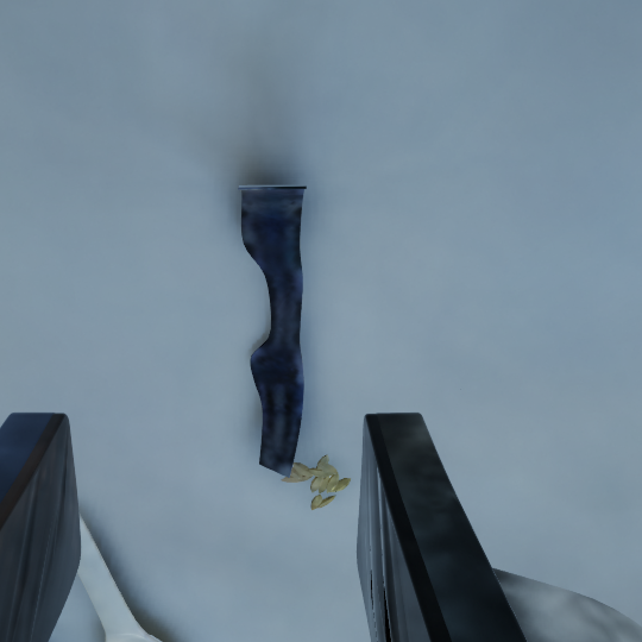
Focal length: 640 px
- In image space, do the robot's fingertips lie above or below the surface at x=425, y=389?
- In the photo, the robot's fingertips are below the surface at x=425, y=389.
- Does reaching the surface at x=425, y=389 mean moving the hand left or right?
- Right.
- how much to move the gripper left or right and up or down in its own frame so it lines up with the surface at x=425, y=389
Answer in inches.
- The gripper should go 2 inches right and 1 inch down.
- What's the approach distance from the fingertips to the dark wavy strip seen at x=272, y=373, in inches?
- Approx. 3 inches.
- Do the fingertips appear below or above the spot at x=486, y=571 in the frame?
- The fingertips appear above the spot at x=486, y=571 in the frame.
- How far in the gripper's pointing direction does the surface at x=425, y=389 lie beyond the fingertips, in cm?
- I'd say 8 centimeters.
